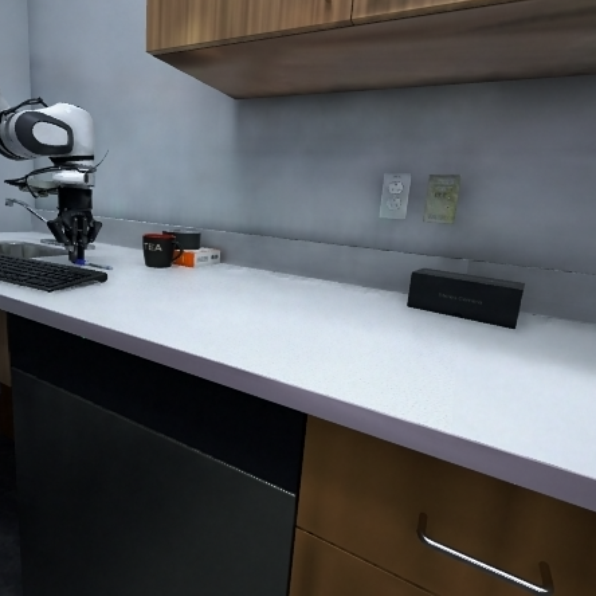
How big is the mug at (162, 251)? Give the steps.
True size ≈ 10.6 cm
Edge pixels: (143, 251), (183, 251)
Apparent size = 183 - 143 = 40 px
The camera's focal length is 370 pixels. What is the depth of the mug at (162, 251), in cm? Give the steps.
Depth = focal length × true size / apparent size = 370 × 10.6 / 40 = 98.0 cm
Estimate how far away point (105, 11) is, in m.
1.30
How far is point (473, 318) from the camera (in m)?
0.73
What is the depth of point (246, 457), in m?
0.48
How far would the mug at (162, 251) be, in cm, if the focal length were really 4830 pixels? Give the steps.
Depth = focal length × true size / apparent size = 4830 × 10.6 / 40 = 1280.0 cm
